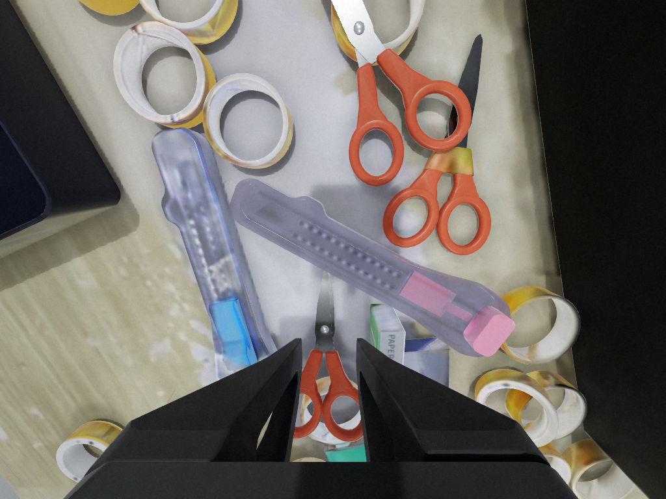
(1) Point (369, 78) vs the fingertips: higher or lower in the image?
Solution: higher
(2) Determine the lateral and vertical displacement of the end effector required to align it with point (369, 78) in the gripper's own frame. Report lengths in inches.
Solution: right by 0.6 / up by 4.5
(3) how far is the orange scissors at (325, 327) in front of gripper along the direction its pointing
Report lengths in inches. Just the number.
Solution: 0.7
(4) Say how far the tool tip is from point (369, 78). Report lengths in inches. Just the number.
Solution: 4.6
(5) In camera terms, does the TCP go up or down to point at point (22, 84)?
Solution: up
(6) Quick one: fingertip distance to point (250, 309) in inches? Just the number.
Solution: 1.7
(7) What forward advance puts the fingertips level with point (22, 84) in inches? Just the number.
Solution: 0.2
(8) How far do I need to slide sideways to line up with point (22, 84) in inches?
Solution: left by 4.5
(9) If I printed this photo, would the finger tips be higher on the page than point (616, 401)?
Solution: yes
